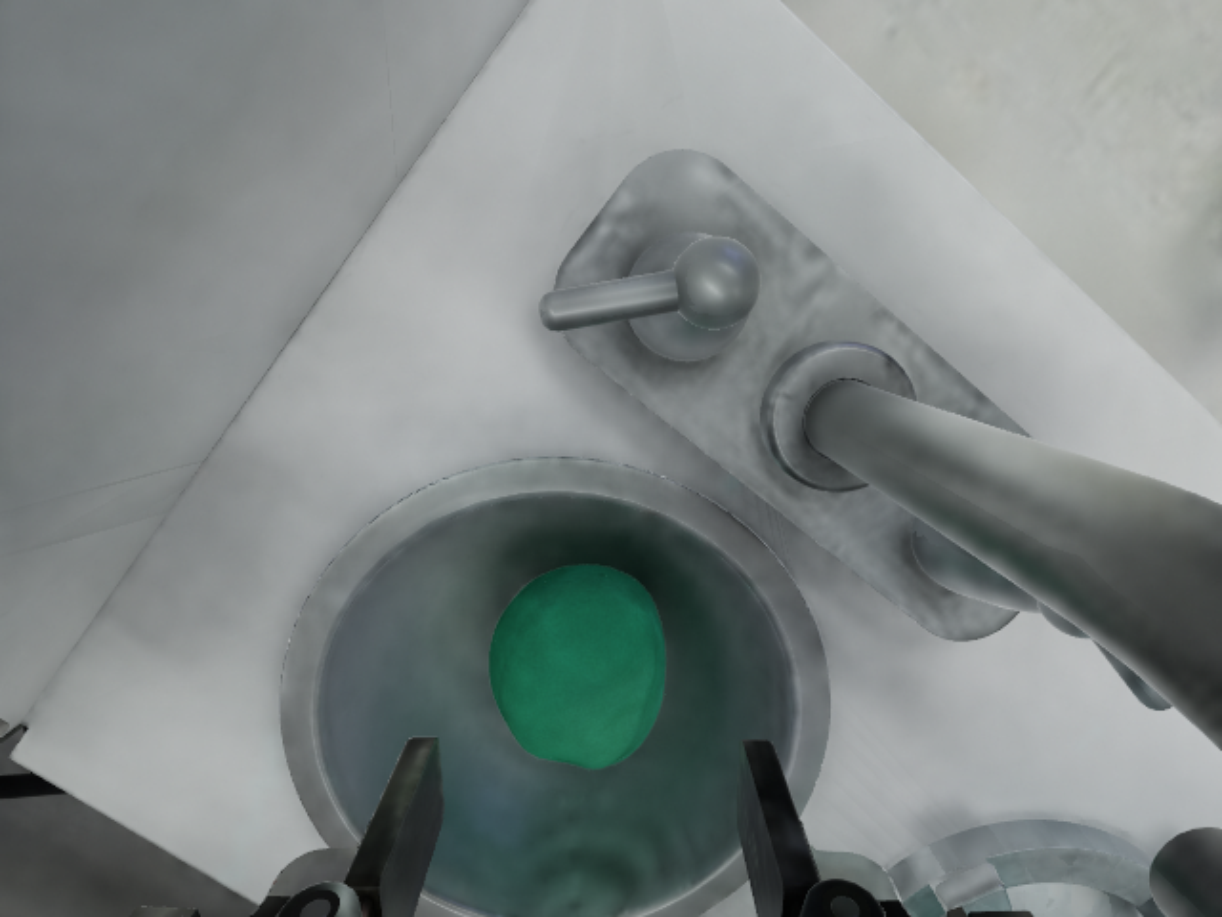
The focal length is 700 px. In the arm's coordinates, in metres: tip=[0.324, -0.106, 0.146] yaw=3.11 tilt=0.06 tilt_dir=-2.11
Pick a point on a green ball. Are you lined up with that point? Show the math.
Green ball: at (596, 703)
Where the gripper would land: (592, 627)
Gap right in the picture ~ 0.001 m
Gap up in the picture ~ -0.021 m
Picture right, in the arm's axes = (cos(yaw), sin(yaw)) = (cos(3.11), sin(3.11)) = (-1.000, 0.032)
Picture up, in the arm's axes = (-sin(yaw), cos(yaw)) = (-0.032, -1.000)
Move = gap right * picture right + gap up * picture up = 0.001 * (-1.000, 0.032) + (-0.021) * (-0.032, -1.000) = (0.000, 0.021) m
Target = tip + move = (0.324, -0.106) + (0.000, 0.021) = (0.324, -0.085) m
Distance to move = sqrt(0.000**2 + 0.021**2) = 0.021 m
Lined up (within 0.02 m)? 0.021 >= 0.02, so no
